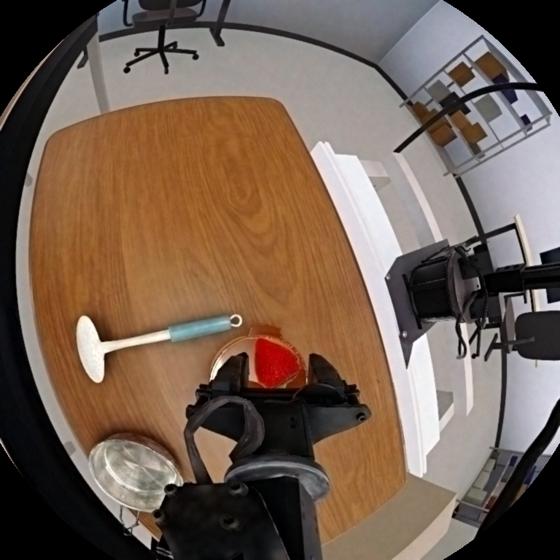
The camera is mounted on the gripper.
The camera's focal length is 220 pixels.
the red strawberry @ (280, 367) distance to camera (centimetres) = 16.3
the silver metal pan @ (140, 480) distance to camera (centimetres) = 13.3
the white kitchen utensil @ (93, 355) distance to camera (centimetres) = 12.9
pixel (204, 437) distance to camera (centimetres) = 17.3
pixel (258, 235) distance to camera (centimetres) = 23.5
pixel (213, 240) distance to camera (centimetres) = 21.6
